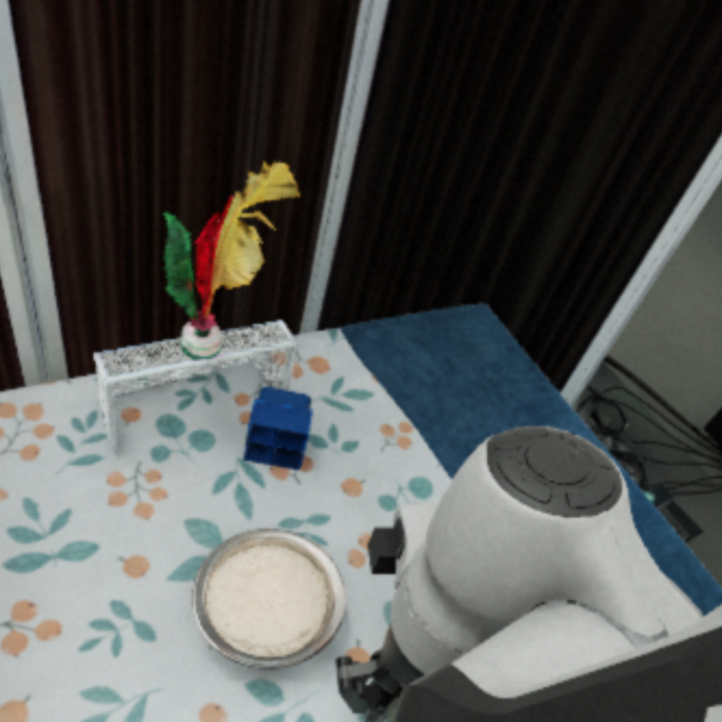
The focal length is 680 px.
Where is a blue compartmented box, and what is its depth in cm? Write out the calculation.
Pixel: (279, 427)
Edge pixels: (271, 465), (286, 389)
Apparent size = √((286 - 271)² + (465 - 389)²) = 77 px
Real size ≈ 8.4 cm
Depth = focal length × real size / apparent size = 680 × 8.4 / 77 = 74.2 cm
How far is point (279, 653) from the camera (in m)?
0.595
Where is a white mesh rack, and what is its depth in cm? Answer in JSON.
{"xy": [188, 364], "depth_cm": 65.3}
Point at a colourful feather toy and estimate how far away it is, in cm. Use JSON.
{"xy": [240, 251], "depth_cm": 58.9}
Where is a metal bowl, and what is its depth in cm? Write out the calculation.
Pixel: (309, 549)
Edge pixels: (191, 599), (345, 599)
Apparent size = 345 - 191 = 154 px
Real size ≈ 13.5 cm
Depth = focal length × real size / apparent size = 680 × 13.5 / 154 = 59.6 cm
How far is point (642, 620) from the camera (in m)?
0.320
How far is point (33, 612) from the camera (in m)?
0.588
